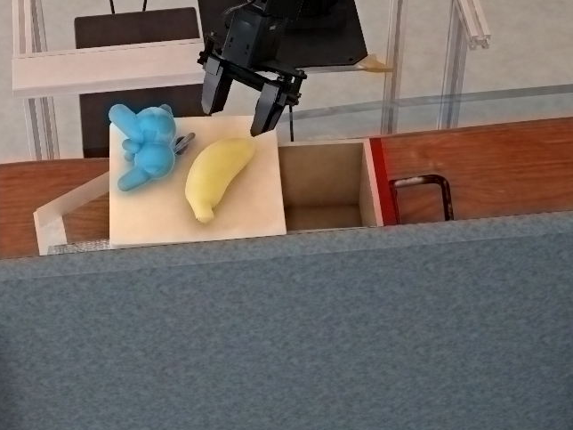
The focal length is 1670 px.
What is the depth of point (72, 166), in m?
1.630
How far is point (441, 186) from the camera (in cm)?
151.9
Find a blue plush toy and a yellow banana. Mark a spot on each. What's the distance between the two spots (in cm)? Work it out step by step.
Blue plush toy: at (142, 148), depth: about 144.9 cm
Yellow banana: at (215, 164), depth: about 143.2 cm
Difference in the image plane: about 6.4 cm
Depth difference = 144.9 - 143.2 = 1.7 cm
Distance = sqrt(difference in the image plane^2 + depth difference^2) = sqrt(6.4^2 + 1.7^2) = 6.6 cm
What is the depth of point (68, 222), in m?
1.579
